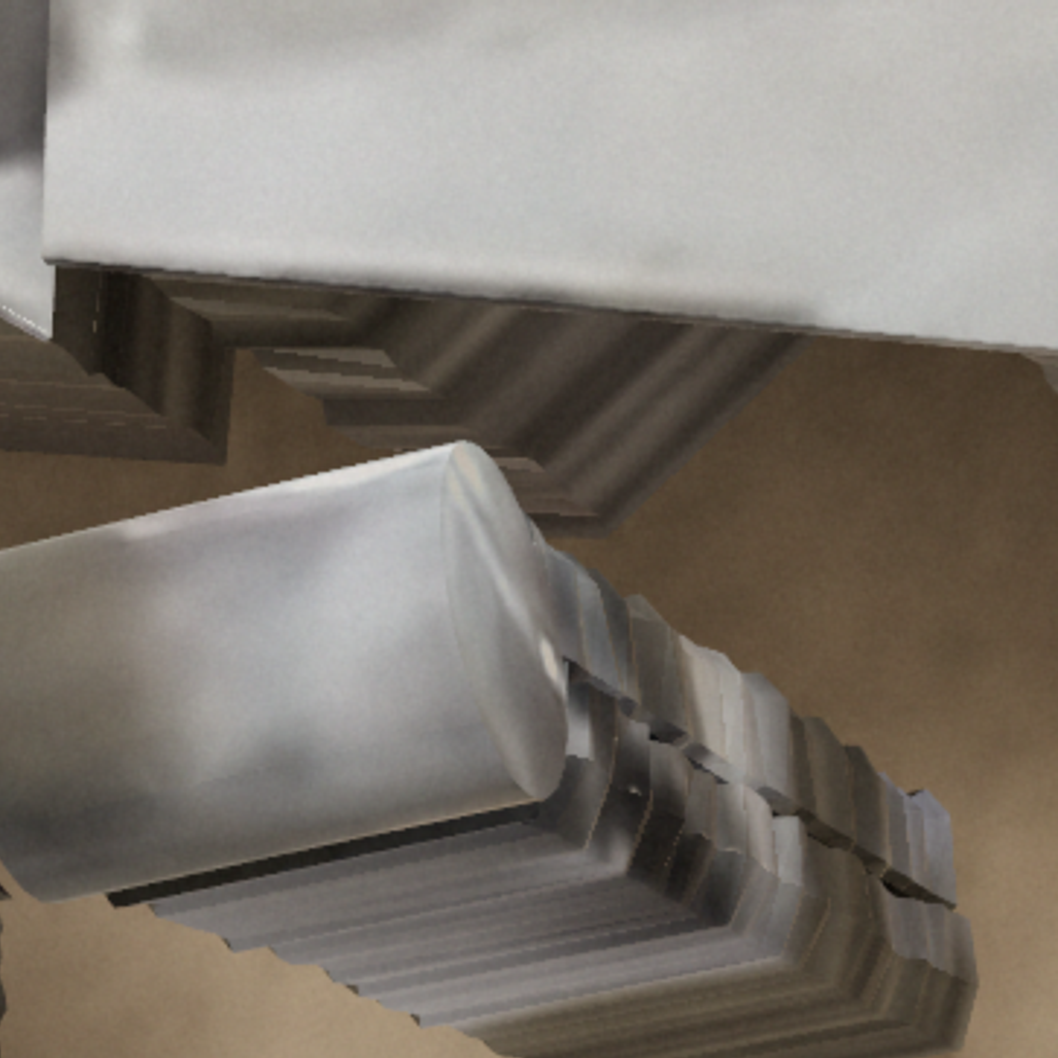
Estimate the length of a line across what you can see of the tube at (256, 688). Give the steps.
True size ≈ 2.9 cm
Edge pixels: (215, 498), (291, 850)
Size in pixels = √((291 - 215)² + (850 - 498)²) = 360 px
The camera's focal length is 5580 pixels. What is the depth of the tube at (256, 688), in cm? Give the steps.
Depth = focal length × true size / size in pixels = 5580 × 2.9 / 360 = 45.0 cm
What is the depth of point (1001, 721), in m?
0.60
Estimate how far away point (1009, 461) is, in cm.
60.8
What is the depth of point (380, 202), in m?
0.50
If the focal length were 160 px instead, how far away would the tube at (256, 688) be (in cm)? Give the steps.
Depth = focal length × true size / size in pixels = 160 × 2.9 / 360 = 1.3 cm
